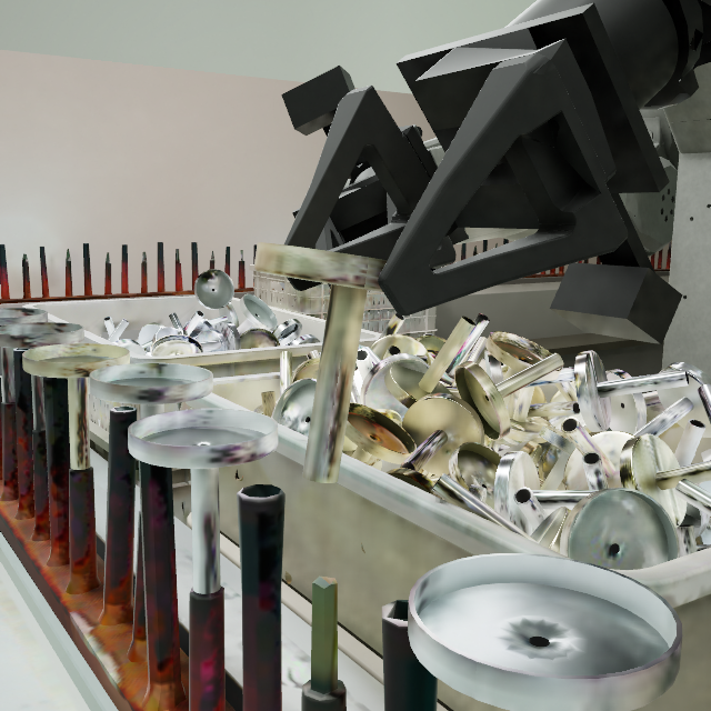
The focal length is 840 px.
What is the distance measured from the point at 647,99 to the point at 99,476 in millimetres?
719

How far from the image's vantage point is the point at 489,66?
0.26 metres

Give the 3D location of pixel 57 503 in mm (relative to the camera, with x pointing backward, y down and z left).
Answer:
(-589, 104, 209)

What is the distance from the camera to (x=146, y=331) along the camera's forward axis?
1381 mm

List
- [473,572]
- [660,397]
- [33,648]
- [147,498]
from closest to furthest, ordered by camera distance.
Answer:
1. [473,572]
2. [147,498]
3. [33,648]
4. [660,397]

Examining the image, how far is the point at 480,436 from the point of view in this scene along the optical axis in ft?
2.06

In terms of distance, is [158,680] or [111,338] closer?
[158,680]

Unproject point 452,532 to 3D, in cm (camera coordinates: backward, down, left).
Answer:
(-46.7, 9.8, -5.4)

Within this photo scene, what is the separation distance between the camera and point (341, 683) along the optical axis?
307mm

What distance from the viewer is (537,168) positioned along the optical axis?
25.8cm

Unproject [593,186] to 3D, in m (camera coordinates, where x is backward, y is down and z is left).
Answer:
(-0.260, -0.052, -0.074)

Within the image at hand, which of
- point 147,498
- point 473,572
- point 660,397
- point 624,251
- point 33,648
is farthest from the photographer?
point 660,397

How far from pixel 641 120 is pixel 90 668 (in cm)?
42.9

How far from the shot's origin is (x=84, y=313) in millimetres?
1373

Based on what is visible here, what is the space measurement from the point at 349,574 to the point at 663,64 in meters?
0.41

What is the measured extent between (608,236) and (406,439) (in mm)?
393

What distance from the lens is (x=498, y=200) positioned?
0.31 m

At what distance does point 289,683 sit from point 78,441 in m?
0.20

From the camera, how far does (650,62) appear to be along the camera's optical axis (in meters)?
0.30

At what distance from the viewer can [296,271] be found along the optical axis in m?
0.26

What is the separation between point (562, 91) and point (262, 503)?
0.601 feet

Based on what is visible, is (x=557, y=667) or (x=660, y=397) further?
(x=660, y=397)

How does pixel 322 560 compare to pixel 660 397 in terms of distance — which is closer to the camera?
pixel 322 560
